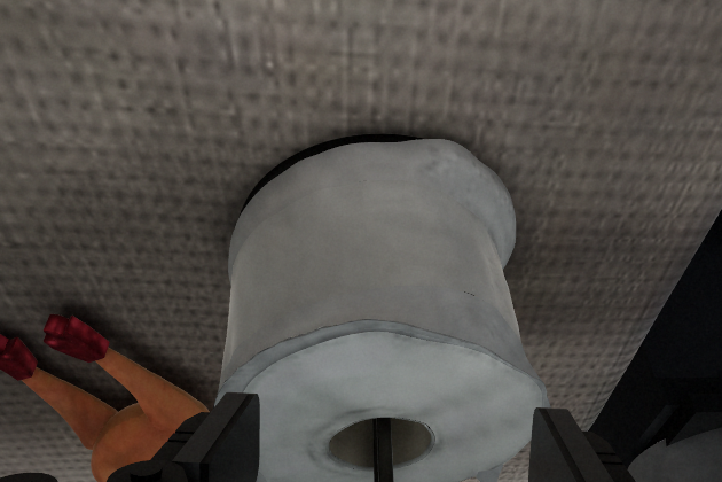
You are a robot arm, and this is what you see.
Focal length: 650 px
[request] State the gripper-frame displacement from the fingertips to the black paper towel holder @ (383, 474). A rough figure will do.
[reply] left by 1 cm; down by 4 cm; forward by 6 cm
[request] Give the depth of the orange rubber chicken @ (149, 417) relative to the camera. A rough figure will do.
[reply] roughly 37 cm
[request] I need to line up with the orange rubber chicken @ (149, 417). How far sideways? A rough figure will do.
[reply] left by 15 cm
[request] Please report the distance between the lens and the surface at (665, 438). A rough figure will do.
[reply] roughly 47 cm
[request] Figure out whether the surface at (665, 438) lies left or right of the hand.
[reply] right
